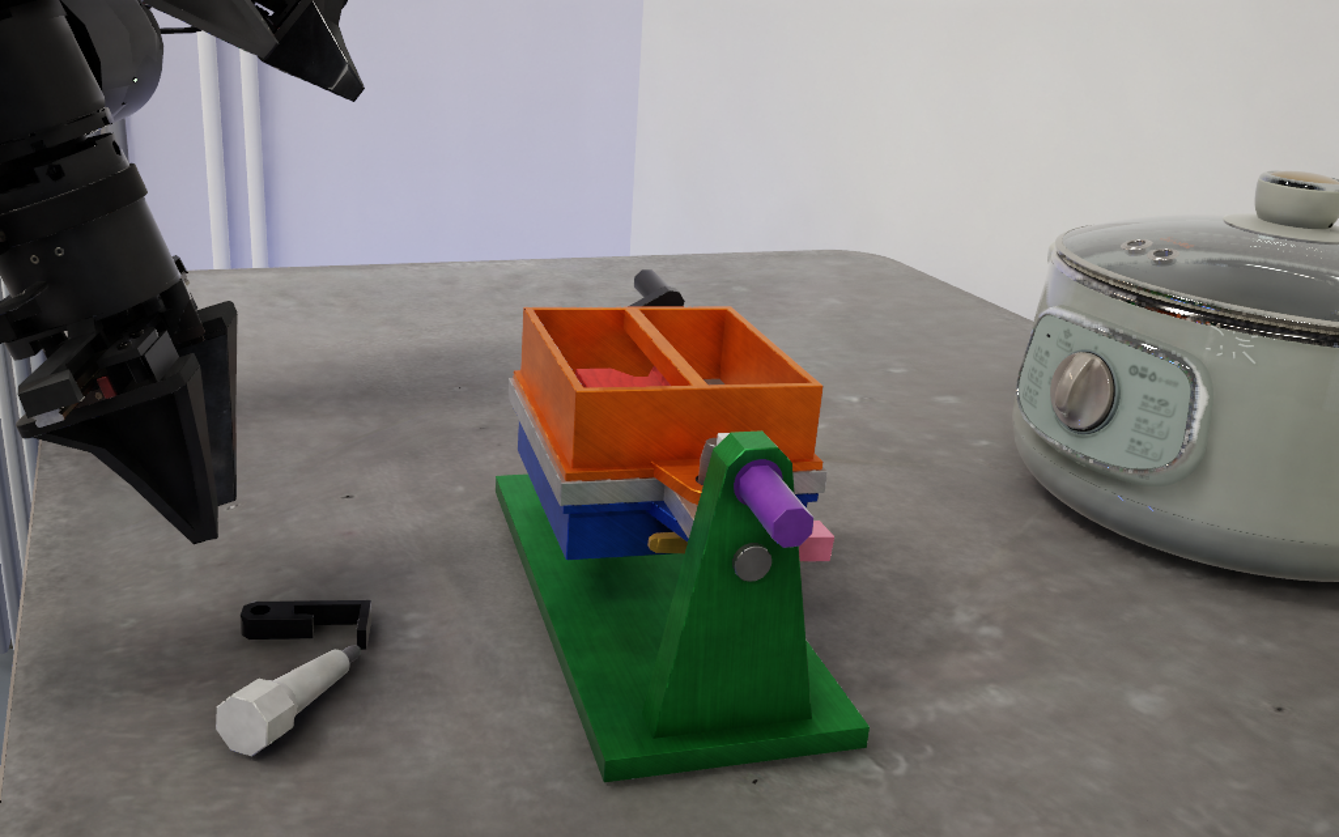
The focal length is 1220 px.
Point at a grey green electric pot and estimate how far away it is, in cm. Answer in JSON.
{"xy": [1218, 403], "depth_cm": 58.4}
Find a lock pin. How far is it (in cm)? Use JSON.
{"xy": [782, 508], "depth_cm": 39.1}
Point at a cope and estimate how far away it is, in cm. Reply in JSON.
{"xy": [551, 345], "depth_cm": 51.3}
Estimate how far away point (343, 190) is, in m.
1.722
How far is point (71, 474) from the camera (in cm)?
65.4
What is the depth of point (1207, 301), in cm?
58.1
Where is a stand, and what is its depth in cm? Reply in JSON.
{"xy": [726, 666], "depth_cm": 44.8}
